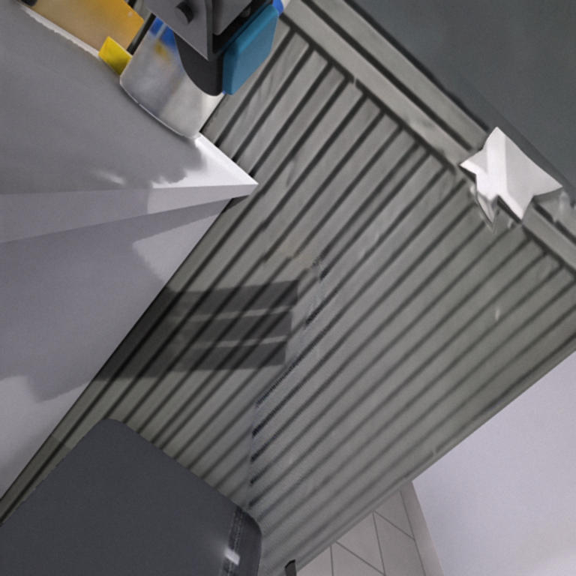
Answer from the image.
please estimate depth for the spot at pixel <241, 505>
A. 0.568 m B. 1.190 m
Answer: A
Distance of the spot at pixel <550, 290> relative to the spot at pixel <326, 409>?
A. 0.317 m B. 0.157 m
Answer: A
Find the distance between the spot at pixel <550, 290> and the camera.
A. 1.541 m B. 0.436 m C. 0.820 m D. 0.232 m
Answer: B
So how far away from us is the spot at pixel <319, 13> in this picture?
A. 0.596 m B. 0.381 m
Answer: B
